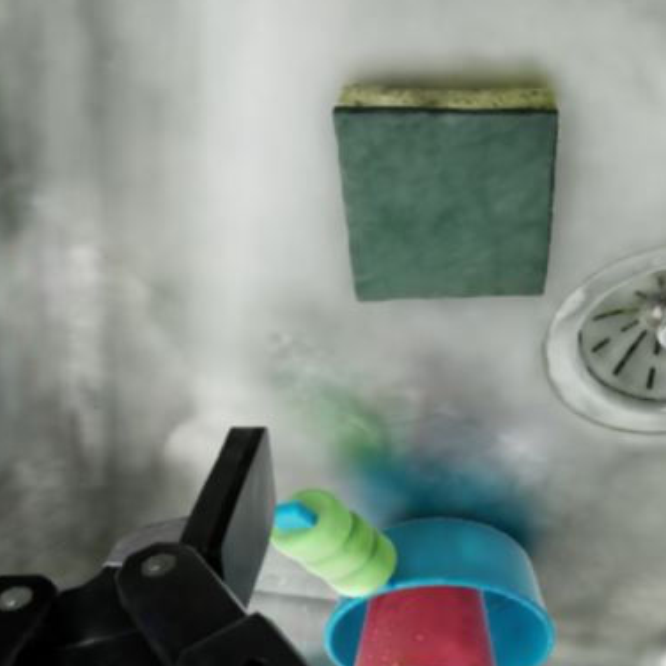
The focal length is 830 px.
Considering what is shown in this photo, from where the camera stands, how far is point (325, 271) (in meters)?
0.324

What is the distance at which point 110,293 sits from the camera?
0.342 meters

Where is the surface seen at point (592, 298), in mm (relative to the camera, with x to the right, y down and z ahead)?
(105, -14, 324)

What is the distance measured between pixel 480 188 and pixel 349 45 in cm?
6.2

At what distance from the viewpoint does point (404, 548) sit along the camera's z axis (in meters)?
0.419

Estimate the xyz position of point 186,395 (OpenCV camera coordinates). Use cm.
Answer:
(-6.2, 2.7, 38.2)

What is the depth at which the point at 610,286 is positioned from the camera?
31.9cm

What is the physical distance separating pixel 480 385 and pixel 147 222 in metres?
0.154

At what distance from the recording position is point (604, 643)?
1.661 ft

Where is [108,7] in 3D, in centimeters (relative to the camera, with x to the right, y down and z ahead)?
(-6.6, -9.8, 25.9)

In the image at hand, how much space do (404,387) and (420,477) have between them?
0.217ft

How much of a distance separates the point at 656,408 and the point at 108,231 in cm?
24.7

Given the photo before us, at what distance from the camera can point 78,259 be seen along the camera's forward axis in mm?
330

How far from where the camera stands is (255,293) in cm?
33.5

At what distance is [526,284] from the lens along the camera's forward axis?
297mm

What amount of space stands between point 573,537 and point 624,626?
0.104 m

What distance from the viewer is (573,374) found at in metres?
0.356

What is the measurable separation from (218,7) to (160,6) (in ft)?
0.057
